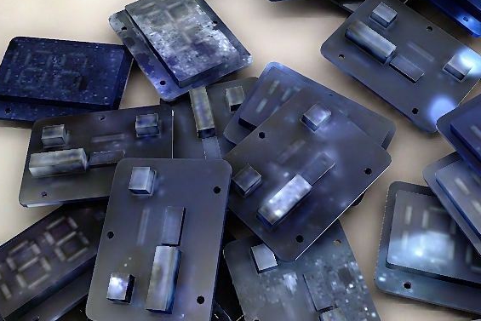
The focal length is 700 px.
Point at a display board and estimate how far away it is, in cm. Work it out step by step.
Position in the image: (390, 36)
Opposite edges: (348, 17), (462, 100)
Span in pixels = √((462 - 348)² + (100 - 17)²) = 141 px
Actual span ≈ 4.4 cm
Distance = focal length × actual span / span in pixels = 700 × 4.4 / 141 = 21.8 cm
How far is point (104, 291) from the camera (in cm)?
17.7
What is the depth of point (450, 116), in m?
0.192
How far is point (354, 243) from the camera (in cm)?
19.7
